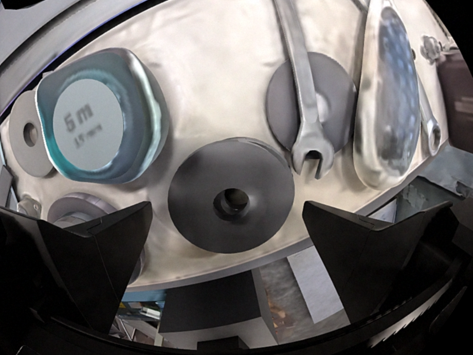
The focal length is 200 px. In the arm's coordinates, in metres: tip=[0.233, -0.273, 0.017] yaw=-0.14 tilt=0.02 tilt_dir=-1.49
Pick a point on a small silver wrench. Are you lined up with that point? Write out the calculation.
Small silver wrench: pixel (294, 35)
Where the gripper would land: (226, 190)
Offset right in the image ~ 0.041 m
Offset up in the image ~ 0.104 m
Image right, in the arm's axes = (cos(yaw), sin(yaw)) = (cos(-0.14), sin(-0.14)) = (0.990, -0.140)
Image up, in the arm's axes = (-sin(yaw), cos(yaw)) = (0.140, 0.990)
Move = offset right * image right + offset up * image up = 0.041 * (0.990, -0.140) + 0.104 * (0.140, 0.990) = (0.055, 0.097) m
Goal = tip + move = (0.233, -0.273) + (0.055, 0.097) = (0.288, -0.176) m
Distance to move = sqrt(0.055**2 + 0.097**2) = 0.112 m
Lined up (within 0.02 m)? 0.112 >= 0.02, so no
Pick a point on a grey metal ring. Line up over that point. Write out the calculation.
Grey metal ring: pixel (205, 162)
Where the gripper would land: (226, 190)
Offset right in the image ~ -0.013 m
Offset up in the image ~ 0.026 m
Image right, in the arm's axes = (cos(yaw), sin(yaw)) = (cos(-0.14), sin(-0.14)) = (0.990, -0.140)
Image up, in the arm's axes = (-sin(yaw), cos(yaw)) = (0.140, 0.990)
Move = offset right * image right + offset up * image up = -0.013 * (0.990, -0.140) + 0.026 * (0.140, 0.990) = (-0.009, 0.028) m
Goal = tip + move = (0.233, -0.273) + (-0.009, 0.028) = (0.224, -0.245) m
Distance to move = sqrt((-0.009)**2 + 0.028**2) = 0.029 m
Lined up before the move (within 0.02 m)? 0.029 >= 0.02, so no
